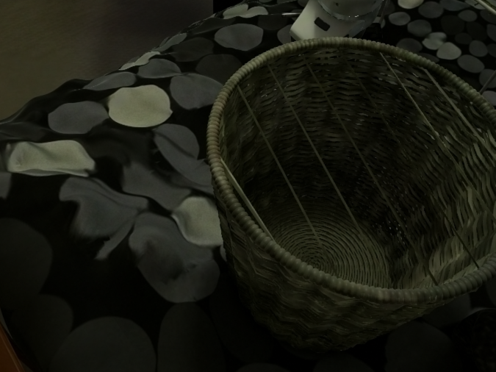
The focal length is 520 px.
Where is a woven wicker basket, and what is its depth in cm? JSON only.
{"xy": [314, 298], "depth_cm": 42.6}
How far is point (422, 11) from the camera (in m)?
0.968
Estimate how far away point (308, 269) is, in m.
0.387
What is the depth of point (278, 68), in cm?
55.7
